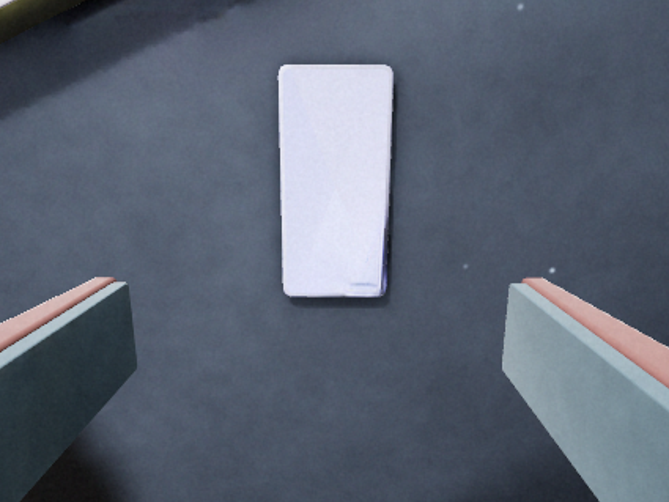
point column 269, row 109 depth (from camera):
12.3 inches
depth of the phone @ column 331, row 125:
12.1 inches
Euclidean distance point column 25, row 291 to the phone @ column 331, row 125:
9.8 inches
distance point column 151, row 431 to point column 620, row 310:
14.3 inches
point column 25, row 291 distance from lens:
13.5 inches
